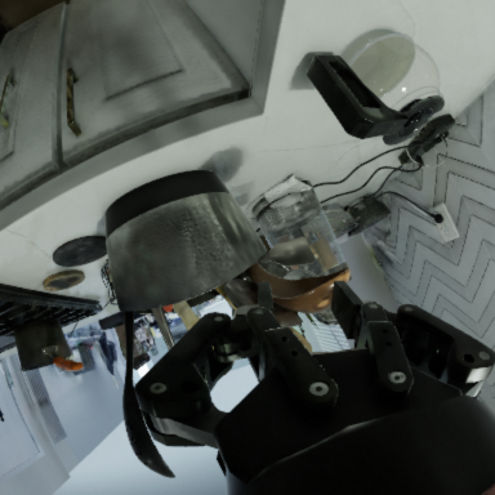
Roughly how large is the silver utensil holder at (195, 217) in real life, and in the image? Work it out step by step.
Real size ≈ 18.6 cm
Edges: (109, 264), (247, 218)
Size in pixels = √((247 − 109)² + (264 − 218)²) = 145 px
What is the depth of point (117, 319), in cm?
126.3
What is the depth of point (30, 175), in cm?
27.5
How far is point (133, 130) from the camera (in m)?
0.308
